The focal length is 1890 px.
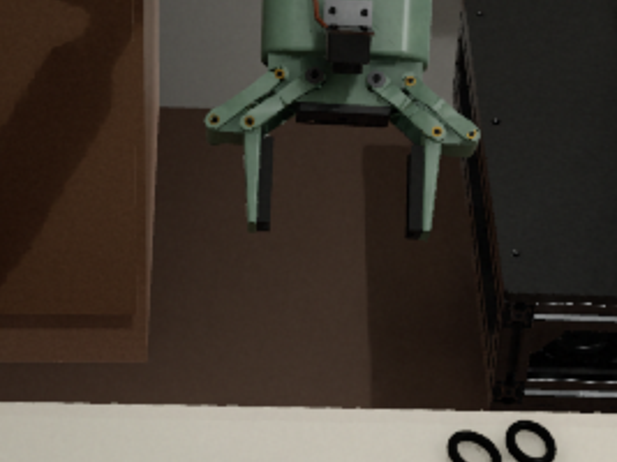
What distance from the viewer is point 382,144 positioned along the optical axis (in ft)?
8.306

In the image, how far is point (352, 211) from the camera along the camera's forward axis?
2.395 metres

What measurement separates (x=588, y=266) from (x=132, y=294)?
578mm

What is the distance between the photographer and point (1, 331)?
6.861 feet

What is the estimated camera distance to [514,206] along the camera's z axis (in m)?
1.749

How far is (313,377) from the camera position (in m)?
2.115

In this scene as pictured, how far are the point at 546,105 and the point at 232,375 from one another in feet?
1.583

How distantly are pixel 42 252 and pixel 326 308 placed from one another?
0.374 meters

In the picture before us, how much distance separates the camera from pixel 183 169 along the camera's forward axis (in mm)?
2458

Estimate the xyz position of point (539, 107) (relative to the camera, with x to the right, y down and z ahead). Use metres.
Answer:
(0.234, -0.125, 1.902)

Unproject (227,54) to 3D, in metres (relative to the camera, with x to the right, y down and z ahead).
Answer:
(-0.108, -0.237, 2.544)

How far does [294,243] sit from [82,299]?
36.6cm

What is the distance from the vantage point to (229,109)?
1.056 meters

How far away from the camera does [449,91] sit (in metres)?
2.590

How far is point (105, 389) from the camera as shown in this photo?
2085 millimetres

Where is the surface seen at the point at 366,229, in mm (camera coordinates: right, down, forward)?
(72, -1, 2362)

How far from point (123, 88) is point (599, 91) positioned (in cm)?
48.6
